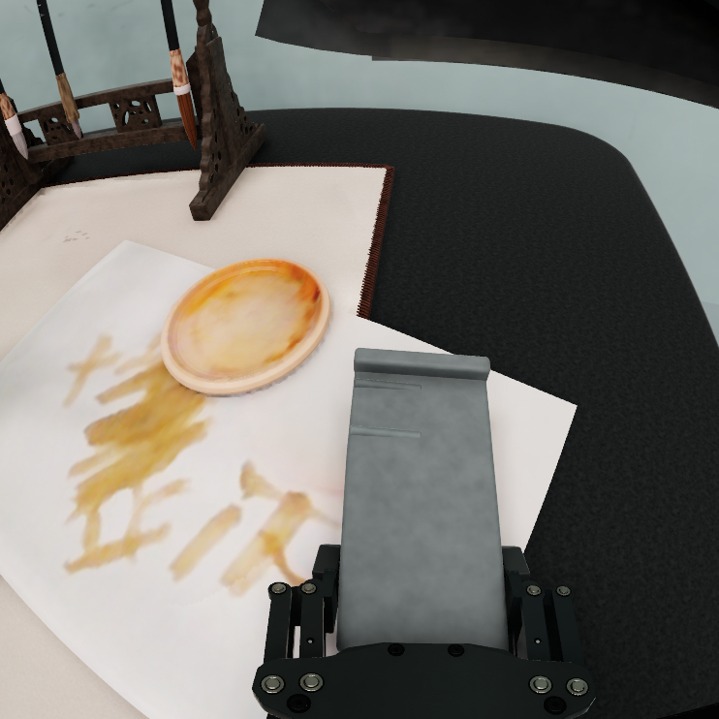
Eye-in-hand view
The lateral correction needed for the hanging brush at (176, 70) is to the left.
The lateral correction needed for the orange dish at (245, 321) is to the left.
